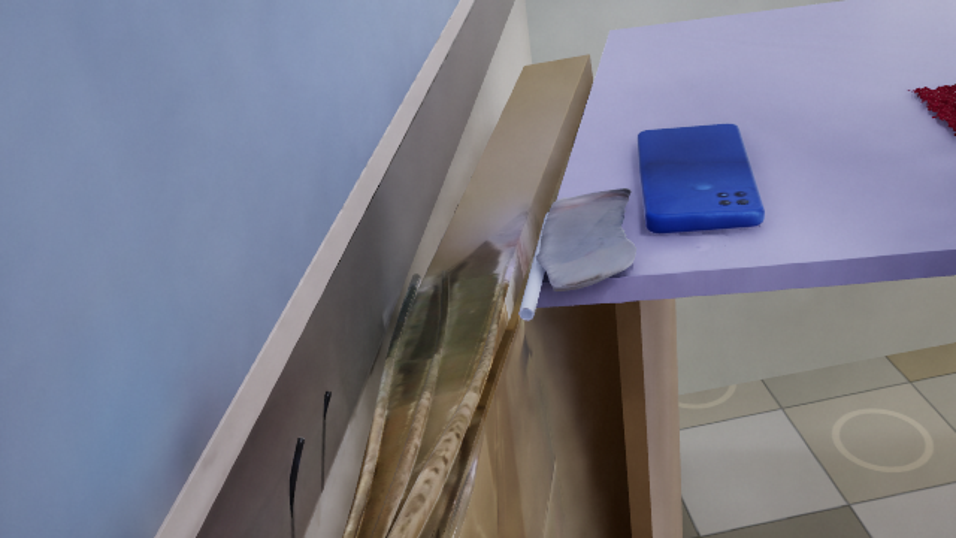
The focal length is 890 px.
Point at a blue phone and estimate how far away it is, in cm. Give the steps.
Position in the image: (696, 195)
Opposite edges: (640, 183), (754, 173)
Apparent size = √((754 − 640)² + (183 − 173)²) = 114 px
True size ≈ 8.2 cm
Depth = focal length × true size ÷ apparent size = 890 × 8.2 ÷ 114 = 64.0 cm
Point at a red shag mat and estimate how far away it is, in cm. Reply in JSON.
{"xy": [935, 97], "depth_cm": 74.7}
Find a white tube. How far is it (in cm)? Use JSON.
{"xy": [534, 296], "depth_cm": 56.5}
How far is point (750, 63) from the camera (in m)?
0.89
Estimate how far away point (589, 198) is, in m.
0.66
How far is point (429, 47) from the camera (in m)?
0.73
